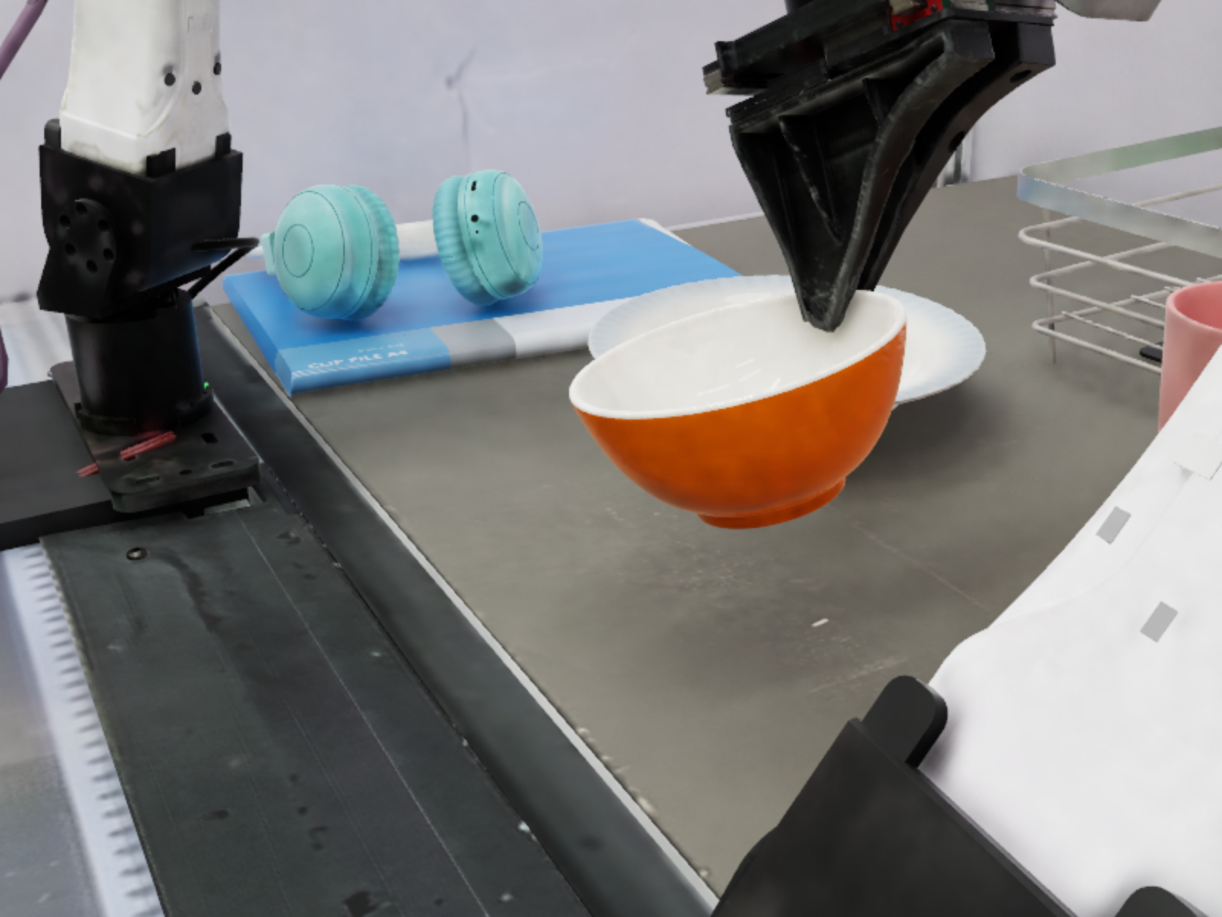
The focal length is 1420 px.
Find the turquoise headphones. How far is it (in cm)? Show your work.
Location: (485, 252)
Endpoints: (264, 259), (541, 234)
Apparent size = sqrt((541 - 264)^2 + (259 - 234)^2) = 278 px
Real size: about 17.3 cm
Depth = focal length * real size / apparent size = 1420 * 17.3 / 278 = 88.4 cm
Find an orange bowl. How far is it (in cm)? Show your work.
Location: (701, 437)
Endpoints: (604, 451), (901, 377)
Apparent size = sqrt((901 - 604)^2 + (451 - 377)^2) = 306 px
Real size: about 10.0 cm
Depth = focal length * real size / apparent size = 1420 * 10.0 / 306 = 46.4 cm
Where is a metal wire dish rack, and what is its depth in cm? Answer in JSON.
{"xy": [1122, 215], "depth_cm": 72.4}
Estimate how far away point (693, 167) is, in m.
1.205
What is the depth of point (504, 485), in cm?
70.5
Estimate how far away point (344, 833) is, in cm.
46.1
